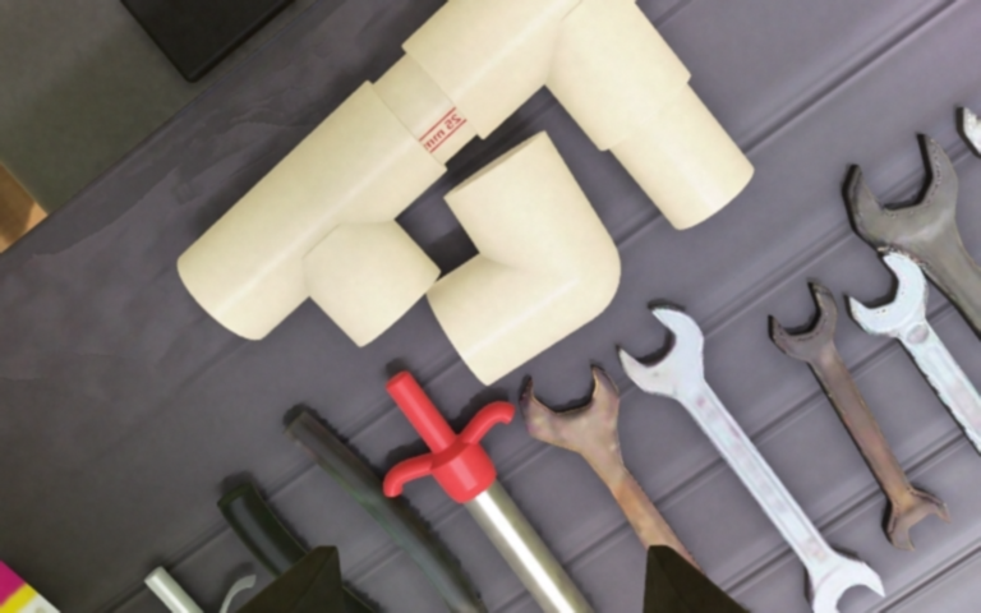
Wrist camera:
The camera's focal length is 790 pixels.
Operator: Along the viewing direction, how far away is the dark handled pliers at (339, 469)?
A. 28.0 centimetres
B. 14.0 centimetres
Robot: A. 28.0 centimetres
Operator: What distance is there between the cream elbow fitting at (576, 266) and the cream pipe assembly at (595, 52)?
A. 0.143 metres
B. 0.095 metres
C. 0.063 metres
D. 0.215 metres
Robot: C. 0.063 metres
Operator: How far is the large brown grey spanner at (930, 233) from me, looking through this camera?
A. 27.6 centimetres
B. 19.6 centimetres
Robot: A. 27.6 centimetres
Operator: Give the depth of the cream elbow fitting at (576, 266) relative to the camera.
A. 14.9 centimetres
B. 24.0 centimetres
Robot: B. 24.0 centimetres
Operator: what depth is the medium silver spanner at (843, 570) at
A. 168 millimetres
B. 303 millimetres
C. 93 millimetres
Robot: B. 303 millimetres
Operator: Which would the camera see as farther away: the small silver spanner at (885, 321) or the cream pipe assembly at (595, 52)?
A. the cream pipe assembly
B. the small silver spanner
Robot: B. the small silver spanner
